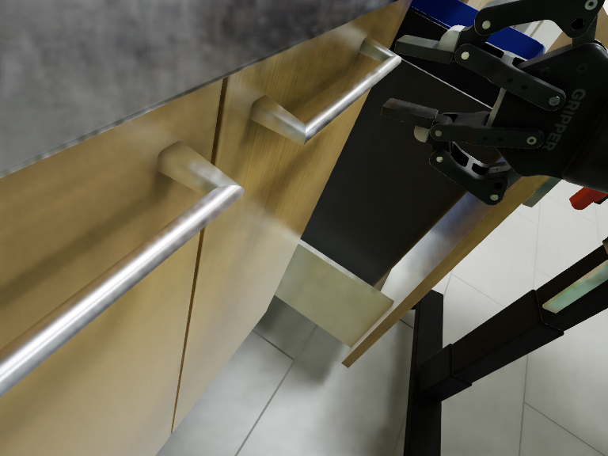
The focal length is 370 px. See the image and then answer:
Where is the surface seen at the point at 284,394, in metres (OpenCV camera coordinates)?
(-0.046, 0.392, 0.868)

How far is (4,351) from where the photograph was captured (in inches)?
3.58

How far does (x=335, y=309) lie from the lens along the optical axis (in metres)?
0.78

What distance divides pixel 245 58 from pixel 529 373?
1325 mm

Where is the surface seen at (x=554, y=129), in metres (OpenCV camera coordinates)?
(0.153, -0.060, 0.226)

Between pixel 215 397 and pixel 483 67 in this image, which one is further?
pixel 215 397

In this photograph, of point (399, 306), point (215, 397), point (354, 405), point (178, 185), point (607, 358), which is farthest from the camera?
point (607, 358)

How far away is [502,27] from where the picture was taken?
0.21m

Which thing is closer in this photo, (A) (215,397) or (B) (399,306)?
(B) (399,306)

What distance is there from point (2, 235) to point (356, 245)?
24.30 inches

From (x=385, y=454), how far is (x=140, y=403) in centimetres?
70.5

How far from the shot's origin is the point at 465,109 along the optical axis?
0.46 m

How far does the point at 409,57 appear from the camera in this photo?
66.3 cm

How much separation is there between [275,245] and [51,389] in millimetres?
323

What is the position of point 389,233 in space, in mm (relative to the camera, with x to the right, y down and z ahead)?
(148, 9, 637)

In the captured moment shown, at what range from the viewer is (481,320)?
1201 mm

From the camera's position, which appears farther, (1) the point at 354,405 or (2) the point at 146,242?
(1) the point at 354,405

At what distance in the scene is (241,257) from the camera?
1.199 ft

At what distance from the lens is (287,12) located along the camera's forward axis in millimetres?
114

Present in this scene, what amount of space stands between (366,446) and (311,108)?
0.83 meters

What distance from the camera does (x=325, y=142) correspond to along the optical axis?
399 mm

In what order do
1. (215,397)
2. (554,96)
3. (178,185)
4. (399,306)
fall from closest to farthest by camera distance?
(178,185) < (554,96) < (399,306) < (215,397)

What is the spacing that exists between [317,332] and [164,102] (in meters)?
0.96
